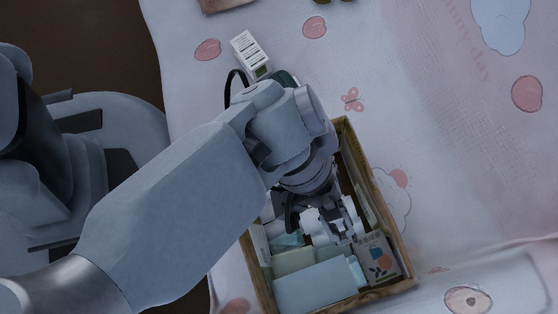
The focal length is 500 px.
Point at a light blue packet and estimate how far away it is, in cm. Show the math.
Location: (358, 278)
Endpoints: (350, 255), (362, 286)
Apparent size = sqrt((362 - 350)^2 + (286 - 255)^2) = 33 px
Physical size: about 5.5 cm
Distance = focal length * physical size / apparent size = 500 * 5.5 / 33 = 83.3 cm
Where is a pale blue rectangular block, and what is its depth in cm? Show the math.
Location: (304, 289)
Endpoints: (276, 301), (351, 273)
Apparent size = sqrt((351 - 276)^2 + (301 - 273)^2) = 80 px
Physical size: about 13.7 cm
Distance = focal length * physical size / apparent size = 500 * 13.7 / 80 = 85.6 cm
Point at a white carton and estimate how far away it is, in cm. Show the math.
Location: (385, 268)
Endpoints: (366, 233), (386, 280)
Apparent size = sqrt((386 - 366)^2 + (280 - 233)^2) = 51 px
Physical size: about 8.7 cm
Distance = focal length * physical size / apparent size = 500 * 8.7 / 51 = 85.3 cm
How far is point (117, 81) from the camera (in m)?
1.649
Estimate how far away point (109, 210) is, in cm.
38.8
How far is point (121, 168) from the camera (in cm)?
127.8
